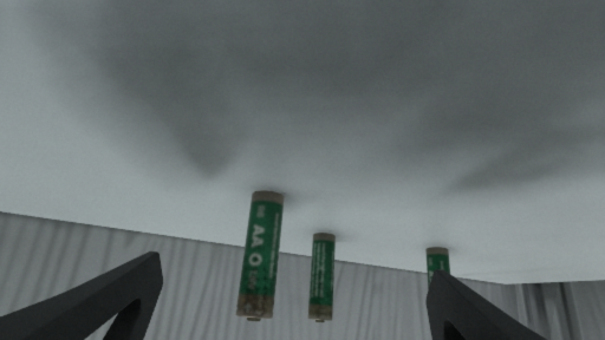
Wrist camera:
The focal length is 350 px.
Distance (the spot at (34, 77), the spot at (490, 182)) (m) ... 0.137
foreground pick, the spot at (553, 26) vs the spot at (490, 182) ... spot at (553, 26)
camera-to-green battery at pixel (258, 250) distance (m) ... 0.133
the spot at (34, 77) depth (from camera) (m) ... 0.081
the spot at (351, 229) to the green battery at pixel (258, 250) straight line (m) ... 0.081
the spot at (351, 229)/the spot at (602, 130) closer to camera ... spot at (602, 130)
distance from camera to the spot at (303, 99) (m) ... 0.082
the spot at (602, 130) → the spot at (553, 26) length (m) ... 0.044
